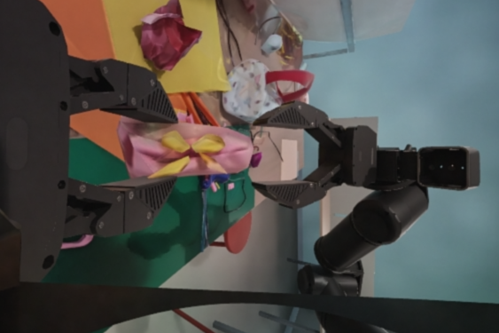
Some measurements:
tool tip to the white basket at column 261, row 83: 0.434 m
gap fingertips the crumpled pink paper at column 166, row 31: 0.275 m
